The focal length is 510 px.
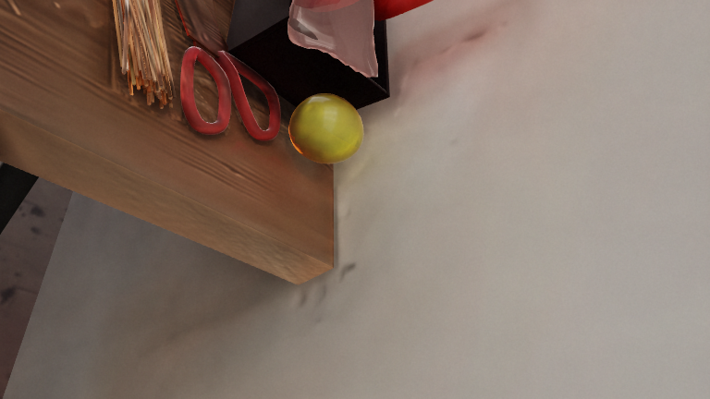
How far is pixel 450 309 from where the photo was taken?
0.34 meters

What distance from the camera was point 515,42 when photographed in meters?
0.40

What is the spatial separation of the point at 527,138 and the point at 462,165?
0.05 meters

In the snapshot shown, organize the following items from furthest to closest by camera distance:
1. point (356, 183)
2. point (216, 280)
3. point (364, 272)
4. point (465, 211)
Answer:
point (216, 280) → point (356, 183) → point (364, 272) → point (465, 211)

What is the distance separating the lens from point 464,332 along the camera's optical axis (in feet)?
1.06

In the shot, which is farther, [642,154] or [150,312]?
[150,312]

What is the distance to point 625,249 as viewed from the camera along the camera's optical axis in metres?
0.28

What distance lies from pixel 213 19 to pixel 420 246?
0.816 ft

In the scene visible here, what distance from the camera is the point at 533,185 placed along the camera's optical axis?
0.34 metres

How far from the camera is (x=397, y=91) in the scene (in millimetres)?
476

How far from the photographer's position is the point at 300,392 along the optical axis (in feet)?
1.30

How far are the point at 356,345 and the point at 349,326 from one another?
0.057 feet

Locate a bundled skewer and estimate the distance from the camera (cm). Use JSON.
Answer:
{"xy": [126, 24], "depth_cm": 32.7}

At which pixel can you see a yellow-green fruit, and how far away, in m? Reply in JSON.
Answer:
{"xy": [324, 131], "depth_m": 0.414}

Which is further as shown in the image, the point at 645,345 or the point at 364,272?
the point at 364,272

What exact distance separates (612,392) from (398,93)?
30.4cm

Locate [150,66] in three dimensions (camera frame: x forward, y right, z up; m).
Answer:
(0.324, -0.130, 0.084)

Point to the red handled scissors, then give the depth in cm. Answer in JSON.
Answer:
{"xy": [222, 74], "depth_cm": 39.8}

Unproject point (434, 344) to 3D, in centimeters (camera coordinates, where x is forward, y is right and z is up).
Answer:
(33.6, 5.2, -9.5)

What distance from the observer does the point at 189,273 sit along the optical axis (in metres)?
0.59
